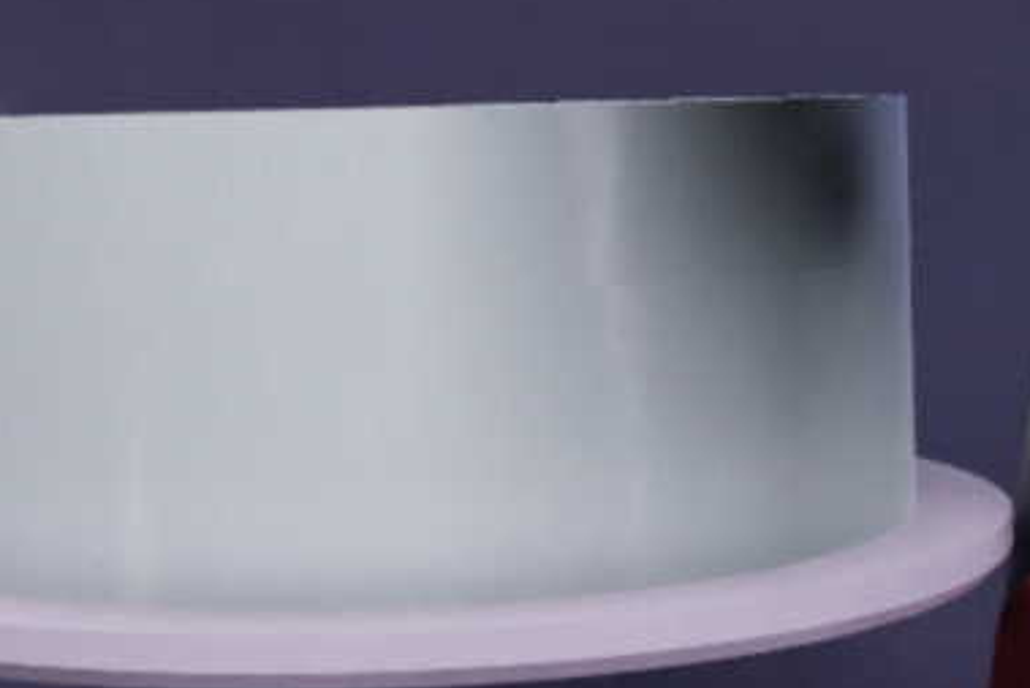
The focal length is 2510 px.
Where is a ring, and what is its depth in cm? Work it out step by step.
Position in the image: (574, 297)
Opposite edges: (368, 108), (382, 687)
Apparent size = √((382 - 368)² + (687 - 108)²) = 579 px
True size ≈ 2.1 cm
Distance = focal length × true size / apparent size = 2510 × 2.1 / 579 = 9.1 cm
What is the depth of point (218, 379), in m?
0.094
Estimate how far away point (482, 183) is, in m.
0.094
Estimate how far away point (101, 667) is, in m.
0.091
